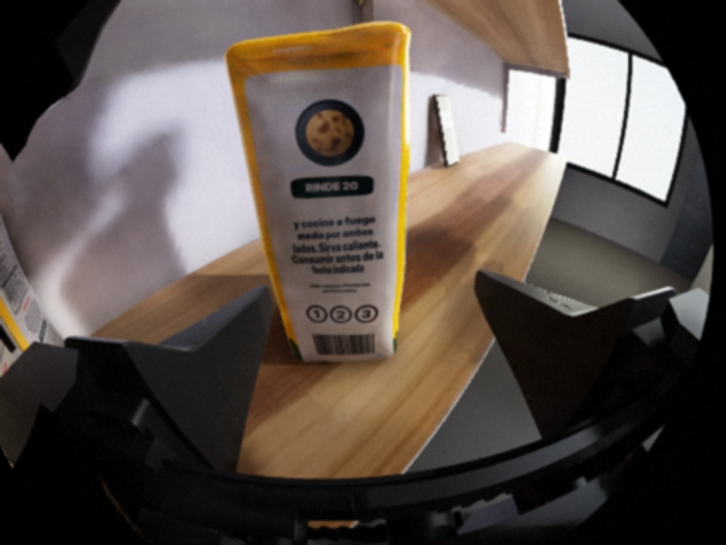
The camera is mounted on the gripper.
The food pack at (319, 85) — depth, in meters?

Close to 0.087 m.

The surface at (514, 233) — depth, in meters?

Close to 0.322 m.

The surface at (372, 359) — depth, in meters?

Close to 0.183 m.

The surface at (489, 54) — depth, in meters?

Close to 0.642 m.

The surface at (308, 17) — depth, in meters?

Close to 0.241 m.

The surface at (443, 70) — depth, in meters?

Close to 0.491 m.

